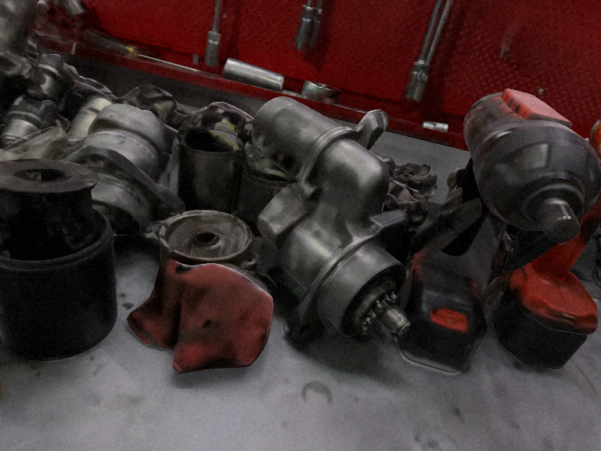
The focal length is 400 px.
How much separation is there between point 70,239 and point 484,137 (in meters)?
0.312

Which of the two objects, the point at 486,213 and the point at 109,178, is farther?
the point at 486,213

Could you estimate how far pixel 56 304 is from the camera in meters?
0.261

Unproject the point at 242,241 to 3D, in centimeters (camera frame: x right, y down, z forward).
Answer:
(-6.0, 1.7, 41.3)

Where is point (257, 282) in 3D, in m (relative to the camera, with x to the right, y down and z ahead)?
(-0.041, 0.053, 0.375)

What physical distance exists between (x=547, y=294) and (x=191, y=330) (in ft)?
1.037

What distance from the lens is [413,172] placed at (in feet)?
1.840

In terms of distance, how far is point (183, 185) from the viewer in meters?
0.437

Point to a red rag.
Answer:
(181,306)

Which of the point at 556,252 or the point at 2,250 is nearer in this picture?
the point at 2,250

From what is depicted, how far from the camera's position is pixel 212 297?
0.290 metres

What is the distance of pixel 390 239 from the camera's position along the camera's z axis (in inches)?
13.78

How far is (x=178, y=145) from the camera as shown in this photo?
1.391 feet

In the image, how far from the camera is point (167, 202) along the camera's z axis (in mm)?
406

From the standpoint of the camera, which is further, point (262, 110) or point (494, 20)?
point (494, 20)

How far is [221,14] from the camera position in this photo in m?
0.551

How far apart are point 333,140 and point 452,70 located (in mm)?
323

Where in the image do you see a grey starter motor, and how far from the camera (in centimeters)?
(351, 286), 30.9 centimeters

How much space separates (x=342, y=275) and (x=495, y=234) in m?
0.276
